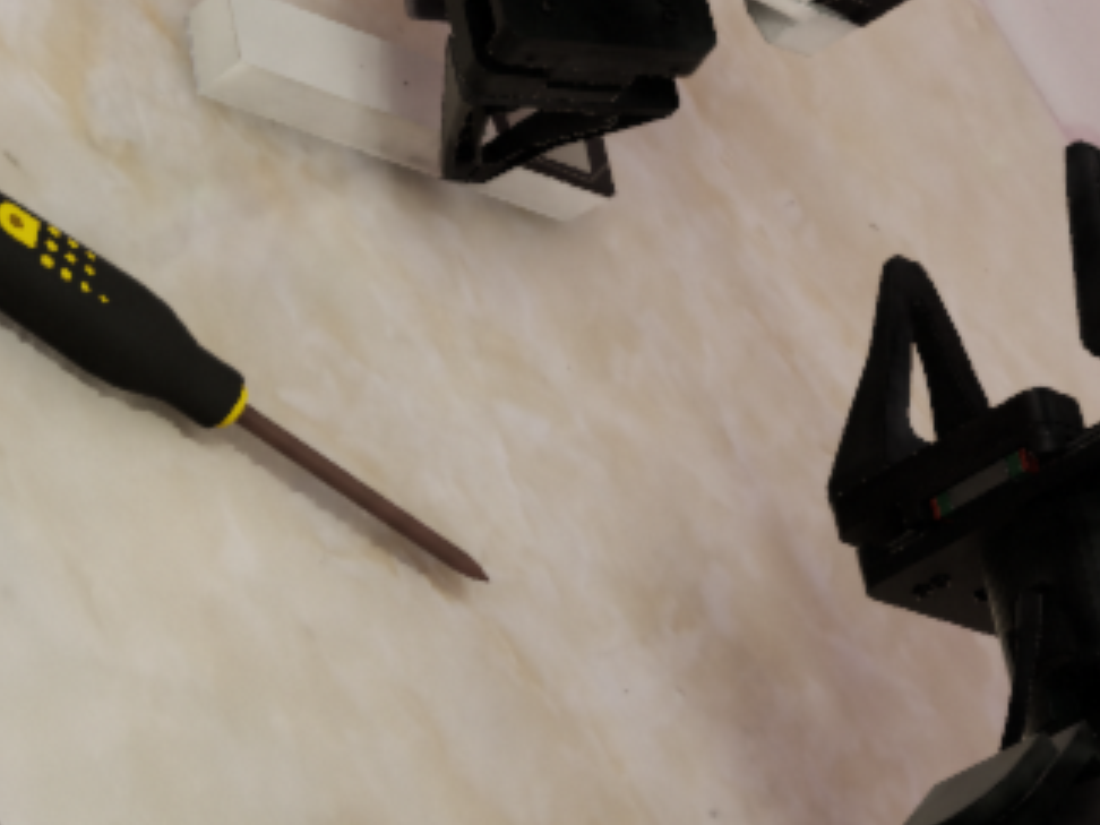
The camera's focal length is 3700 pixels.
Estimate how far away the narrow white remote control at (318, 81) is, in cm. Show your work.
Actual span ≈ 3.4 cm
Edge pixels: (302, 130), (339, 24)
Span in the image = √((339 − 302)² + (130 − 24)²) = 112 px
Depth = focal length × actual span ÷ span in the image = 3700 × 3.4 ÷ 112 = 112.3 cm
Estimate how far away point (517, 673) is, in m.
1.066
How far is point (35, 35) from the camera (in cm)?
104.1
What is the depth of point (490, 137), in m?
1.136
